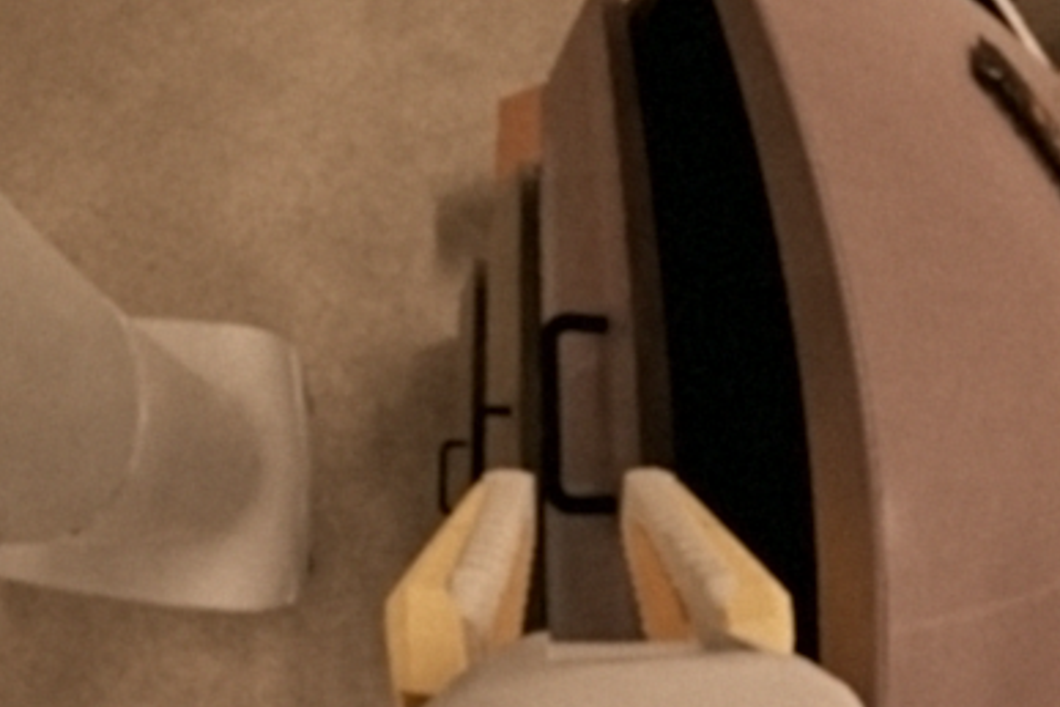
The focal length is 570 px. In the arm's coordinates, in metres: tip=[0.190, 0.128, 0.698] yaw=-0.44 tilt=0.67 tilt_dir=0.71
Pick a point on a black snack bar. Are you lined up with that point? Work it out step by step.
Black snack bar: pixel (1012, 100)
Going straight down, the gripper lands at: (413, 509)
Gap right in the image ≈ 0.230 m
Gap up in the image ≈ 0.180 m
Image right, in the arm's axes = (cos(yaw), sin(yaw)) = (cos(-0.44), sin(-0.44)) = (0.905, -0.426)
Image up, in the arm's axes = (-sin(yaw), cos(yaw)) = (0.426, 0.905)
Move = gap right × image right + gap up × image up = 0.230 × (0.905, -0.426) + 0.180 × (0.426, 0.905) = (0.285, 0.065) m
New position = tip + move = (0.190, 0.128) + (0.285, 0.065) = (0.475, 0.193) m
Length of the move = √(0.285² + 0.065²) = 0.292 m
Lined up (within 0.02 m)? 0.292 ≥ 0.02, so no
